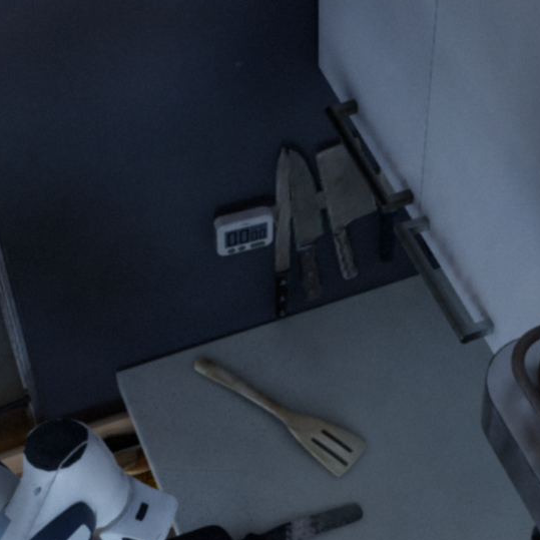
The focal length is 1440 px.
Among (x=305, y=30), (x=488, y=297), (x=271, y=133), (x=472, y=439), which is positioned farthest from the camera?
(x=472, y=439)

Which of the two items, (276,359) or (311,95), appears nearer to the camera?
(311,95)

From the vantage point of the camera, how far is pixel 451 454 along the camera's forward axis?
2.038 metres

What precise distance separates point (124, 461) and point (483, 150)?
37.79 inches

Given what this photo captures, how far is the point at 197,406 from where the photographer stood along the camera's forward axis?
2.100m

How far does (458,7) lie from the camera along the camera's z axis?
1.342 m

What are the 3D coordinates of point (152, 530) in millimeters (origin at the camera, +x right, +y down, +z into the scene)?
(-132, 293, 1612)

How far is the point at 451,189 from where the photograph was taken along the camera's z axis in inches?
59.29

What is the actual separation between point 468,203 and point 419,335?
720 millimetres

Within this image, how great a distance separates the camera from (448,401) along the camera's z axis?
6.874ft

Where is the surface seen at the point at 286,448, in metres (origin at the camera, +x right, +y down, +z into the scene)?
(0.023, 0.255, 2.051)

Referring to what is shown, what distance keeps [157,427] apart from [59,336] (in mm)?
194

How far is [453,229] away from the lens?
60.52 inches

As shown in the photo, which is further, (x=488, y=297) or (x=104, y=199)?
(x=104, y=199)

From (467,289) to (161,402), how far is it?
2.263 feet

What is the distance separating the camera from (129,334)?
210.4cm

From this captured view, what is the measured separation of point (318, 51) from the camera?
5.948 feet

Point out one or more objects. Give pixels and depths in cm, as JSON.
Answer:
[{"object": "knife", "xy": [282, 243], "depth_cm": 204.4}, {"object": "slotted wooden turner", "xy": [298, 427], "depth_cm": 205.6}, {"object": "digital timer", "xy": [228, 236], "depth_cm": 195.6}]
